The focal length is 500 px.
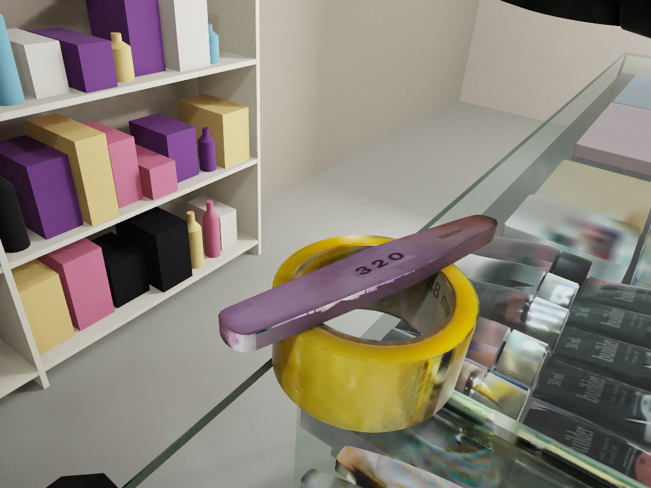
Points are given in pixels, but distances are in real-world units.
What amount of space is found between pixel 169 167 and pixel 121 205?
0.661 ft

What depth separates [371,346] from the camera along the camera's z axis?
0.22 m

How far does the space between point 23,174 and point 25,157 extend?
0.184 feet

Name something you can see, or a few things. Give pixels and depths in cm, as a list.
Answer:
- purple nail file [335, 289]: 23.7 cm
- yellow tape roll [311, 358]: 22.7 cm

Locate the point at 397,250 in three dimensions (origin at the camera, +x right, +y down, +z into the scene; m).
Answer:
(0.039, 0.003, 0.269)

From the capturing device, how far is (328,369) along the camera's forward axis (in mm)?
224

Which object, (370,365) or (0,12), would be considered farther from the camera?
(0,12)

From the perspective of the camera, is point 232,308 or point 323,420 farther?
point 323,420

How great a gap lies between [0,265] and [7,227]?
0.10 metres

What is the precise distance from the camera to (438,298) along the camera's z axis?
0.28 meters

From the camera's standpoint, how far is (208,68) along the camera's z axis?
1660 mm

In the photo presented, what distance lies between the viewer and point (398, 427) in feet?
0.79

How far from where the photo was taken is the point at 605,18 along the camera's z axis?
0.861ft

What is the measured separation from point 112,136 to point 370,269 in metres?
1.51

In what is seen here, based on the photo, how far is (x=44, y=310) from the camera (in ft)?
5.06

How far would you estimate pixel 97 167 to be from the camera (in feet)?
4.80

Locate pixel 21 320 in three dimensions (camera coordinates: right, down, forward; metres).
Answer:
(-0.866, 0.218, 1.425)

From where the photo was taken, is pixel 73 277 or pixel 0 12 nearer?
pixel 0 12
